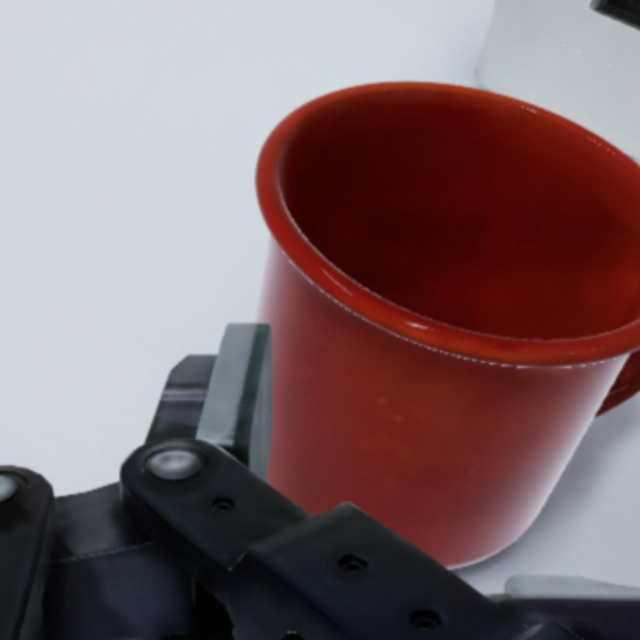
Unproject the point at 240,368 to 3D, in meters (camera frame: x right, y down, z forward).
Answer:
(-0.011, 0.006, 0.138)

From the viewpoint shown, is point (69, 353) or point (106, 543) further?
point (69, 353)

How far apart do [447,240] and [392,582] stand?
0.581 ft

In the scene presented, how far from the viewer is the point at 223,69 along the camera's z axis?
0.383 meters

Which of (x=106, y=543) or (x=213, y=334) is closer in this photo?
(x=106, y=543)

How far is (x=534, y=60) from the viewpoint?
1.280 feet

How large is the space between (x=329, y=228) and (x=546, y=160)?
5.3 cm

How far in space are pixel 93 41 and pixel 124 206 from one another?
99 mm

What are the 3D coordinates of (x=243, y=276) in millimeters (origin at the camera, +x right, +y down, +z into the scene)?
(-22, -13, 299)

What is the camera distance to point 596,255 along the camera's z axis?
9.16 inches

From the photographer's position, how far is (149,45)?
0.387 m

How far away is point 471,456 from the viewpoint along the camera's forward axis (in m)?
0.197

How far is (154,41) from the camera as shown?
0.389 metres

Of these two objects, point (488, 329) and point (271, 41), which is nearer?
point (488, 329)

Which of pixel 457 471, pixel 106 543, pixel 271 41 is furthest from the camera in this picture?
pixel 271 41

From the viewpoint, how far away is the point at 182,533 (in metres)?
0.103

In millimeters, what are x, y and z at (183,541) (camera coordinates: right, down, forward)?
(-13, 22, 102)

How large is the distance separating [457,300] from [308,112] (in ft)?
0.252

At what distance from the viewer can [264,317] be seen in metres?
0.212

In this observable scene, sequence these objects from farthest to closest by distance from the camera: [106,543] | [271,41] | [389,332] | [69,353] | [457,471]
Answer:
[271,41] → [69,353] → [457,471] → [389,332] → [106,543]

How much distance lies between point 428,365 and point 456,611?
3.84 inches

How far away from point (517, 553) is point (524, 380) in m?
0.076

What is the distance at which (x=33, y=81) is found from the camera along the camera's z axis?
355mm
